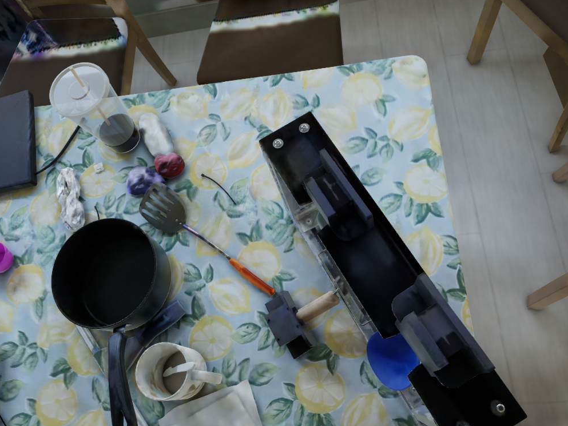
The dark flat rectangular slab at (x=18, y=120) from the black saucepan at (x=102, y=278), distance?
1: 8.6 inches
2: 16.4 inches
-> 2
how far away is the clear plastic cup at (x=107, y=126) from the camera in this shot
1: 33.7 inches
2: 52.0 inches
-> 1
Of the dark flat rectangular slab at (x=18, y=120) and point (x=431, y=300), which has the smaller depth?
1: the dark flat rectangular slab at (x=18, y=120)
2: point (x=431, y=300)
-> 2
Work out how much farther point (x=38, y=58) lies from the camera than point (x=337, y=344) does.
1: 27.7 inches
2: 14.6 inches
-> 1
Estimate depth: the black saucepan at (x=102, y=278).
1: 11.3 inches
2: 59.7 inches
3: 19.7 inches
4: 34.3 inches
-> 4
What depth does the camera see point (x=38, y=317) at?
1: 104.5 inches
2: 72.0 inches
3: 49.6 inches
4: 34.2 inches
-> 4
